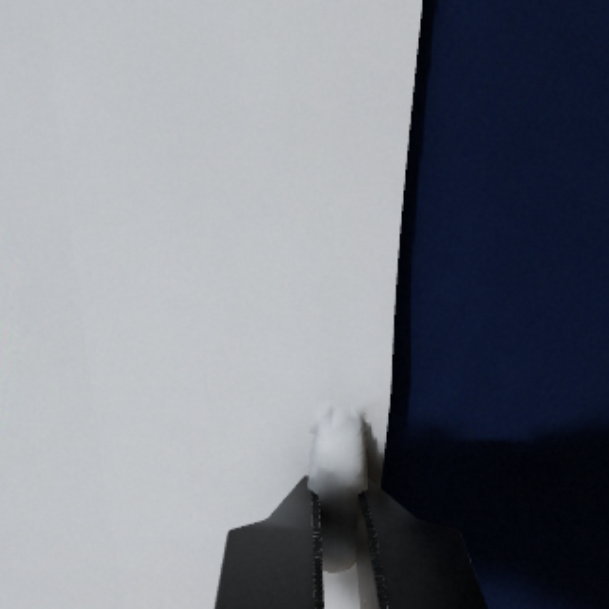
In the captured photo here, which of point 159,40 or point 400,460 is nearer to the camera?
point 159,40

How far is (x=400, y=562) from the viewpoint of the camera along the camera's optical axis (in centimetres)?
10.8

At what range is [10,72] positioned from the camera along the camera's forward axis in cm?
12.4

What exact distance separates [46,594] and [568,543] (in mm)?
114

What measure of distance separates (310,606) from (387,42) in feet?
0.247

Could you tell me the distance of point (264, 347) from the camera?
14.1 cm

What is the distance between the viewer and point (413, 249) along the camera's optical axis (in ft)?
0.464

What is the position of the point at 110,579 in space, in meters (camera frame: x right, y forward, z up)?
(-0.042, 0.179, -0.060)

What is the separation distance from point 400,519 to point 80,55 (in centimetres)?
8.2

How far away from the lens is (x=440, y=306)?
0.483ft

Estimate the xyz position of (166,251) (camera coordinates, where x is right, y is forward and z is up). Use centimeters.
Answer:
(-2.2, 13.6, 0.8)

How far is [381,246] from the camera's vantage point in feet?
0.432

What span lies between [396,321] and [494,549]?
63mm

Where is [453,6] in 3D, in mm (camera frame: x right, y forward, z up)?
(21, 122, 42)

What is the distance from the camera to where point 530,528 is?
0.575ft

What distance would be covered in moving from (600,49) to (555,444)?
2.96 inches

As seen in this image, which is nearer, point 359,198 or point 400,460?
point 359,198

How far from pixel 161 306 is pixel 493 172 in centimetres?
5.8

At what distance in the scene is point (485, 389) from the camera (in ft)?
0.513

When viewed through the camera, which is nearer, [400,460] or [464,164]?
[464,164]

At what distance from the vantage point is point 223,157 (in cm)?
12.8
